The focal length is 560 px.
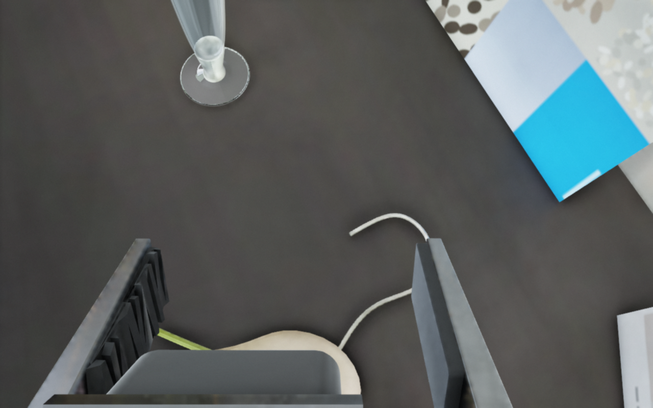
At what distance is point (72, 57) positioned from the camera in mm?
384

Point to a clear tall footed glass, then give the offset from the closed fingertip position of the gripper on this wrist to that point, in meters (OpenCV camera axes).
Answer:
[205,23], offset (-0.057, -0.119, 0.155)

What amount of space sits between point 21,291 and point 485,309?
0.272m

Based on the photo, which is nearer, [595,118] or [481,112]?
[595,118]

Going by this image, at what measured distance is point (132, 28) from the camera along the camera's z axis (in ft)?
1.287

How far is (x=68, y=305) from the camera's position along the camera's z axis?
32.5 cm

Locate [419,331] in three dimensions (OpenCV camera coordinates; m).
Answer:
(0.024, 0.033, 0.146)

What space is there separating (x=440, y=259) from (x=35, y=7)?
1.247ft

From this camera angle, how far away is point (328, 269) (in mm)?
334

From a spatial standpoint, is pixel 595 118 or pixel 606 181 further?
pixel 606 181

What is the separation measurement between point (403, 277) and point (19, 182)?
246 mm

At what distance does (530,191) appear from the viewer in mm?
352

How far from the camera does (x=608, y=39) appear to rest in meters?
0.295

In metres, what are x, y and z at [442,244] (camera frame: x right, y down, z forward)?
(0.031, 0.011, 0.150)

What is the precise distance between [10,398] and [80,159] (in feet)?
0.477

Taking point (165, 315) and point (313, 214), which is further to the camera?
point (313, 214)

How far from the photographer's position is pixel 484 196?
1.150ft

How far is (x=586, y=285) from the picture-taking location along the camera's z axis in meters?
0.331
